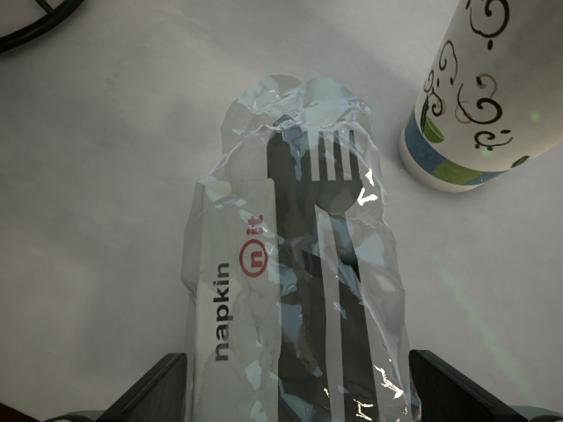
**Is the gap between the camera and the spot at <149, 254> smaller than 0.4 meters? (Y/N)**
Y

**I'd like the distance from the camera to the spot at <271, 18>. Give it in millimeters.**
Depth: 229 millimeters.

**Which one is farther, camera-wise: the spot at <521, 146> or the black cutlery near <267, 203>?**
the spot at <521, 146>

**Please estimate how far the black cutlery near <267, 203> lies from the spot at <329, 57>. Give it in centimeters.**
~16.5 centimeters

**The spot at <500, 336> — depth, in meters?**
0.144 meters, roughly.

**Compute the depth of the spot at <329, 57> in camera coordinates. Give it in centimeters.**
21.3 centimeters, roughly.

